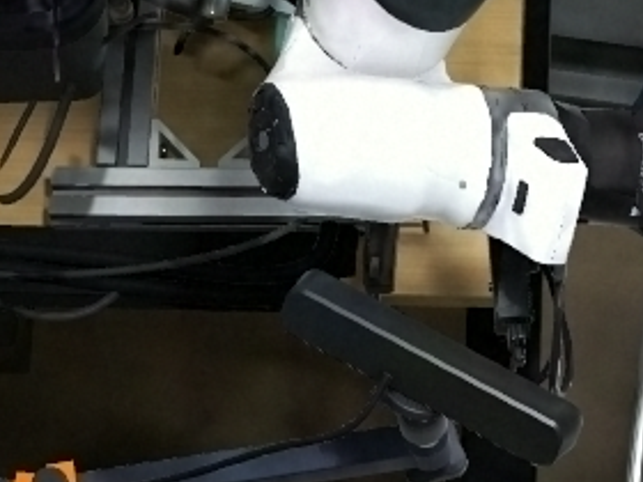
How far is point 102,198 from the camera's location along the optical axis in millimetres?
3046

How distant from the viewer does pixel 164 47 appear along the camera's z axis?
3.120 meters

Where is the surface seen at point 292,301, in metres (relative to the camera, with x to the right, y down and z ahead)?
(-0.015, 0.032, 2.210)

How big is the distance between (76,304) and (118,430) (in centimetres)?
72.4

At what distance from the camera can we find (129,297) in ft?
10.041

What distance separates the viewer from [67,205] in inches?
119.95

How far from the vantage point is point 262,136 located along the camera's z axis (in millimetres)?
2477

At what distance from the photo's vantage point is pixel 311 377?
3792mm

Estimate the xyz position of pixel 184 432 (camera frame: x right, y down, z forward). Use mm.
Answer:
(-125, 175, 3788)

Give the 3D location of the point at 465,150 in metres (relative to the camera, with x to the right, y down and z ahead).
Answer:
(0.086, -0.054, 2.475)

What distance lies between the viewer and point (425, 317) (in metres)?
3.798

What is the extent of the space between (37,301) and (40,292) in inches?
0.79

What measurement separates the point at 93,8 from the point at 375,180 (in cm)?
51.8

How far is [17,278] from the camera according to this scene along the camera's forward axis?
10.057ft

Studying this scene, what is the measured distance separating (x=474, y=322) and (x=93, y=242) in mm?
658

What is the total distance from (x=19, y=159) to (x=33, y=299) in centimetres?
10.7

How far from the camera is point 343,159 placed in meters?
2.450
